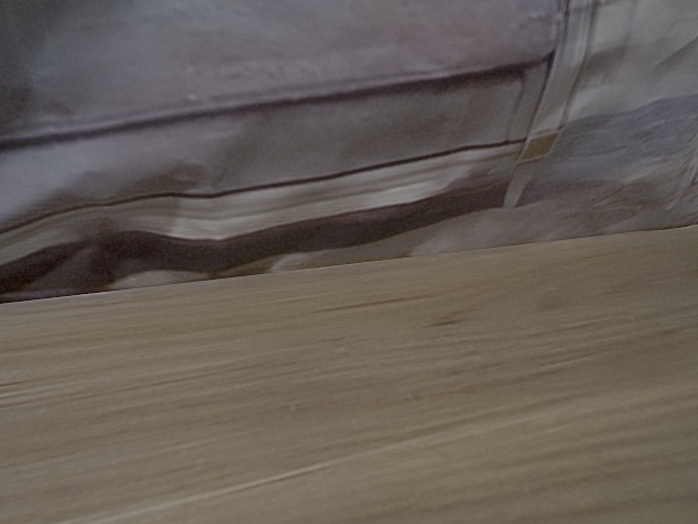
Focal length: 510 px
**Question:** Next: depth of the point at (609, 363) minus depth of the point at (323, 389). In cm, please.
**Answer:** 4.1 cm

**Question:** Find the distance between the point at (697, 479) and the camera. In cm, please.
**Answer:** 22.6 cm

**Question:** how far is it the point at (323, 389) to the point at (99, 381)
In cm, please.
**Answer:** 11.2 cm

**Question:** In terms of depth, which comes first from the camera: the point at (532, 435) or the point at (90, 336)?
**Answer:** the point at (532, 435)

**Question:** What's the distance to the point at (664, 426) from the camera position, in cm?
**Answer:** 25.5 cm

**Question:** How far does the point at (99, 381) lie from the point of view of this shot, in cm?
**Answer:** 24.7 cm

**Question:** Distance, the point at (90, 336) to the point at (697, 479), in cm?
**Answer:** 30.8 cm

